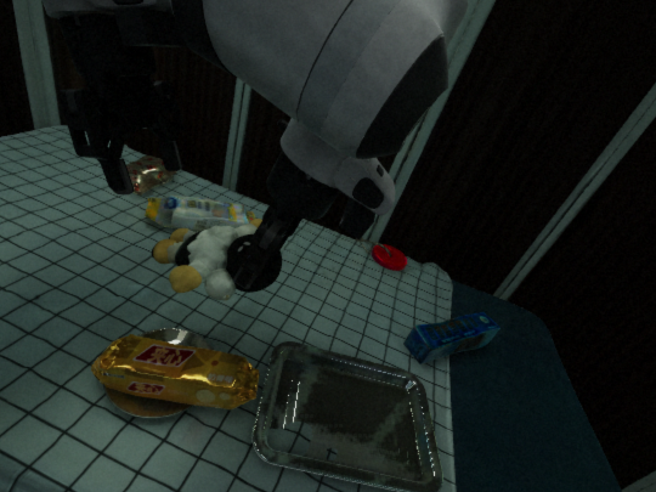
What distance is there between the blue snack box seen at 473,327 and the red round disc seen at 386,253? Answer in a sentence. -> The actual distance between the blue snack box seen at 473,327 and the red round disc seen at 386,253 is close to 27.8 cm.
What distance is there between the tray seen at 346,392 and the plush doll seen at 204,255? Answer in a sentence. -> The actual distance between the tray seen at 346,392 and the plush doll seen at 204,255 is close to 28.7 cm.
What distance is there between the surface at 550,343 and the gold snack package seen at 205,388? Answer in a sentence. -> The actual distance between the surface at 550,343 and the gold snack package seen at 205,388 is close to 76.5 cm.
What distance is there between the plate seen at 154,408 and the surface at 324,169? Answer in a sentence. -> The actual distance between the plate seen at 154,408 and the surface at 324,169 is close to 34.2 cm.
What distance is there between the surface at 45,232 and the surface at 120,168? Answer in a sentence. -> The actual distance between the surface at 45,232 and the surface at 120,168 is close to 34.5 cm.
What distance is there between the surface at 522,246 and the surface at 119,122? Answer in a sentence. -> The actual distance between the surface at 522,246 and the surface at 119,122 is close to 96.7 cm.
